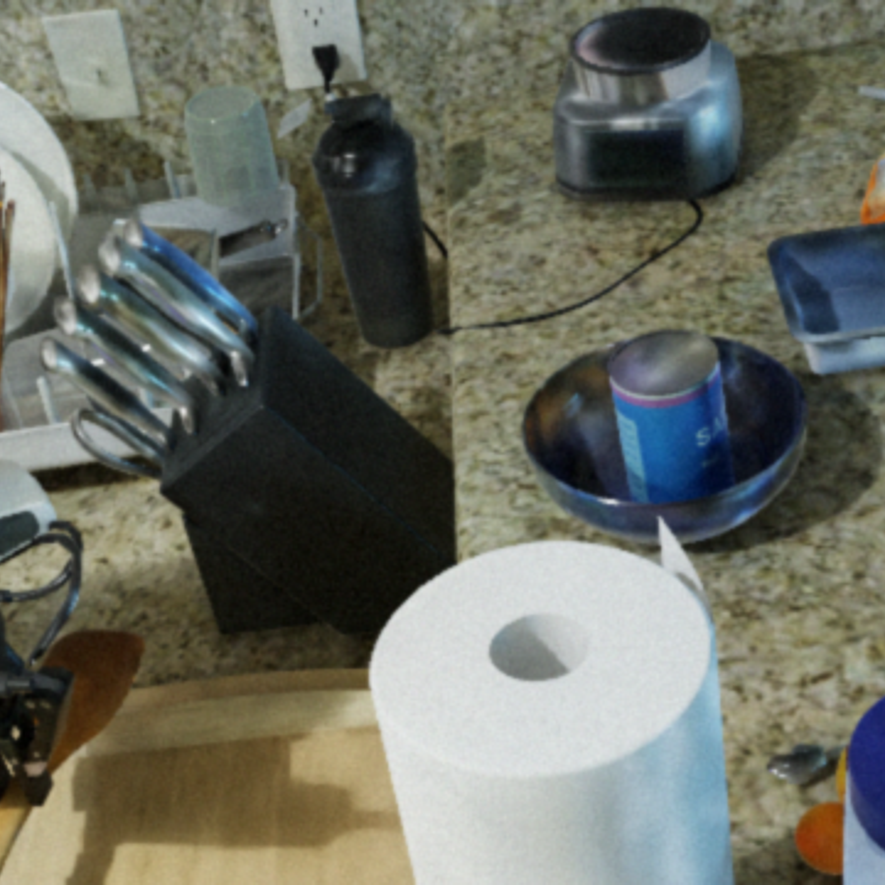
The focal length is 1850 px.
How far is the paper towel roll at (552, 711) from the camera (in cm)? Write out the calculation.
Actual size ~ 13.7 cm
Edge pixels: (379, 725), (719, 698)
Size in the image = sqrt((719 - 379)**2 + (725 - 698)**2) = 341 px
Distance = focal length * actual size / size in the image = 1850 * 13.7 / 341 = 74.3 cm
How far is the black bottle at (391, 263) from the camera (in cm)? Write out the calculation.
Actual size ~ 7.5 cm
Edge pixels: (344, 273), (427, 257)
Size in the image = sqrt((427 - 344)**2 + (273 - 257)**2) = 85 px
Distance = focal length * actual size / size in the image = 1850 * 7.5 / 85 = 163.2 cm
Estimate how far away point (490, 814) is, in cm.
72.7
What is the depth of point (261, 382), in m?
1.273
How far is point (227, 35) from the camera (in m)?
1.749
